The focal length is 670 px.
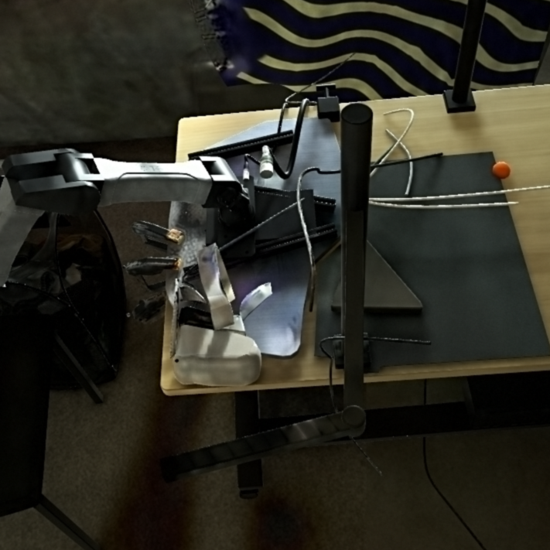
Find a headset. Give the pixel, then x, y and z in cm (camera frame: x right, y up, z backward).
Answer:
[221, 343], at (-8.6, -11.1, -107.9)

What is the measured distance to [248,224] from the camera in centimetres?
127.0

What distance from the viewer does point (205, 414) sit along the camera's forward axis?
1906mm

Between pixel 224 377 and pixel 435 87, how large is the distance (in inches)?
51.89

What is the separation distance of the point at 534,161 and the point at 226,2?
0.944m

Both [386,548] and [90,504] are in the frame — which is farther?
[90,504]

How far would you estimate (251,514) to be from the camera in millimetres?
1736

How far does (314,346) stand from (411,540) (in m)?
0.790

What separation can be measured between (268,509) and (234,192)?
3.099 ft

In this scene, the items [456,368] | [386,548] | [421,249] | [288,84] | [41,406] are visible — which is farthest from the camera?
[288,84]

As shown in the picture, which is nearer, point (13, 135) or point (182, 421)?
point (182, 421)

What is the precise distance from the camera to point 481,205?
4.123 ft

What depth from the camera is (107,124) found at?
2.322 m

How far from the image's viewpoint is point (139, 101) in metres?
2.213

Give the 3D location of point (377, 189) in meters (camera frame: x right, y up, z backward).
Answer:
(0.204, 0.170, -1.342)

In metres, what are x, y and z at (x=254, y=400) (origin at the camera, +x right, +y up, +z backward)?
(-0.054, -0.336, -1.798)

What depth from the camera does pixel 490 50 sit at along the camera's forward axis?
75.26 inches

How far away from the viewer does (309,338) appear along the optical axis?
1167 millimetres
